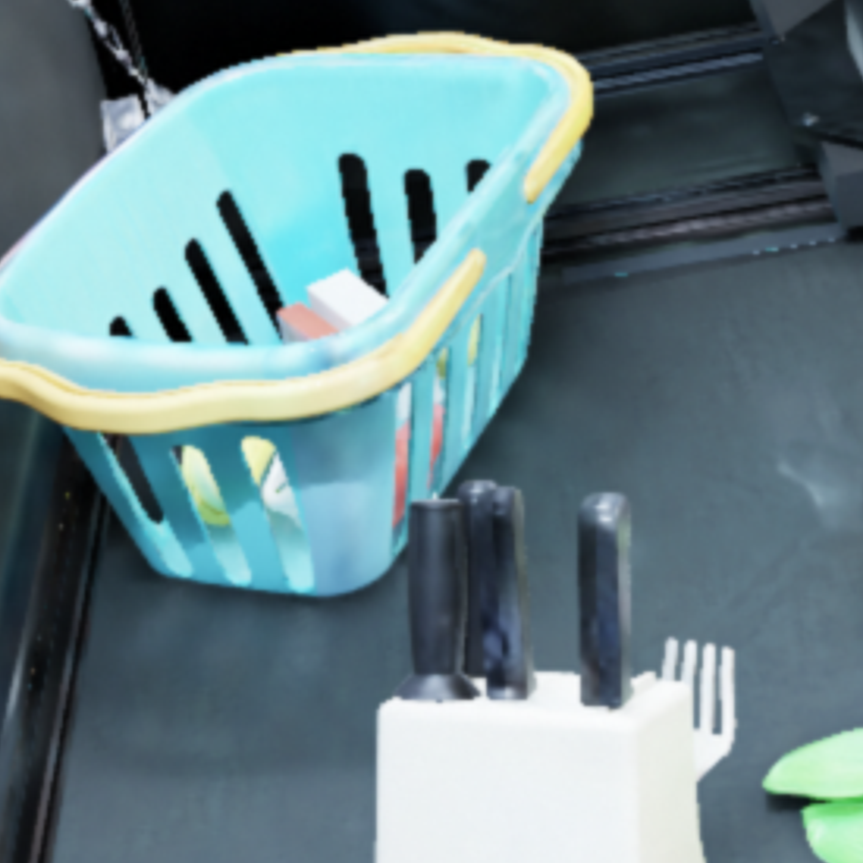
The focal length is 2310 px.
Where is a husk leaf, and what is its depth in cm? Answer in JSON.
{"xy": [839, 767], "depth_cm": 74.5}
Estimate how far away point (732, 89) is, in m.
1.20
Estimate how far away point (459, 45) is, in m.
1.00
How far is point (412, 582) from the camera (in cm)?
61.7
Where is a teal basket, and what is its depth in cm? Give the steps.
Pixel: (296, 224)
Endpoints: (108, 498), (556, 50)
Apparent size = sqrt((556 - 108)^2 + (498 - 50)^2) = 634 px
True size: about 26.1 cm
Distance = focal length * true size / apparent size = 2310 * 26.1 / 634 = 95.1 cm
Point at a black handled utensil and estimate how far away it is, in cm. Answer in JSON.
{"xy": [604, 594], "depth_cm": 59.3}
